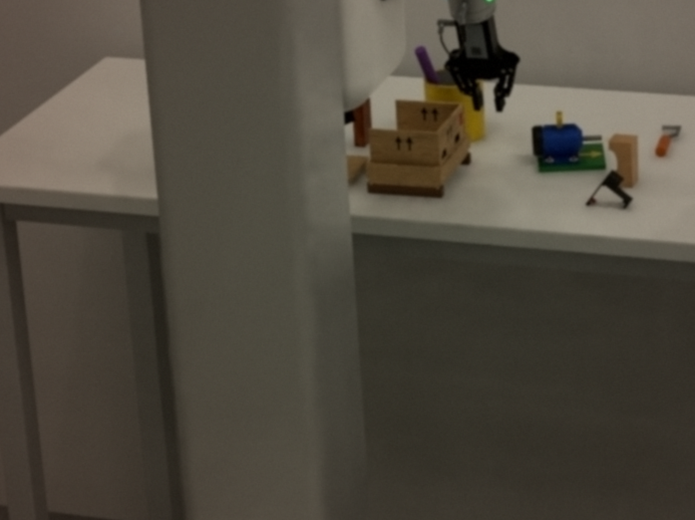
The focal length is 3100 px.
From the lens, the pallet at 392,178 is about 12.5 feet away.
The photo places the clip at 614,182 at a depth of 12.2 feet.
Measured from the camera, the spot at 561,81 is 13.6 feet away.
